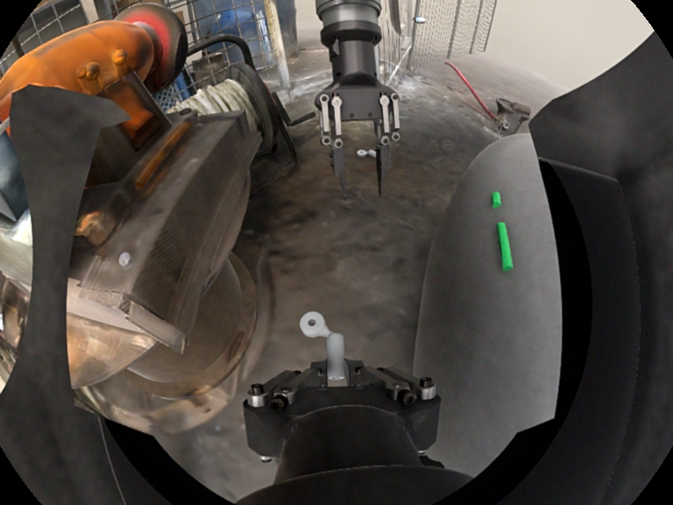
distance camera to the white connector at 335,351 ... 0.21 m
the wire mesh panel at 282,62 distance from viewpoint ... 0.75 m
3D dist the wire mesh panel at 282,62 to the white connector at 335,351 ... 0.93 m
which nearer the cable reel at 246,91 vs the spot at pixel 477,286 ... The spot at pixel 477,286
